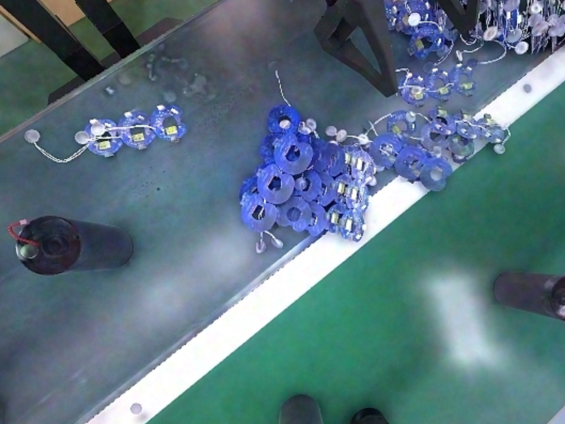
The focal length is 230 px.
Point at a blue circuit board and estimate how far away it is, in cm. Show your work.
Pixel: (169, 134)
Endpoints: (152, 114), (186, 131)
Size in pixels = sqrt((186 - 152)^2 + (131 - 114)^2) = 38 px
Physical size ≈ 5.0 cm
Depth = focal length * physical size / size in pixels = 230 * 5.0 / 38 = 30.3 cm
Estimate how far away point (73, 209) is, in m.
0.302
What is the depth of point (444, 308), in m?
0.358
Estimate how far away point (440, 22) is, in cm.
34.2
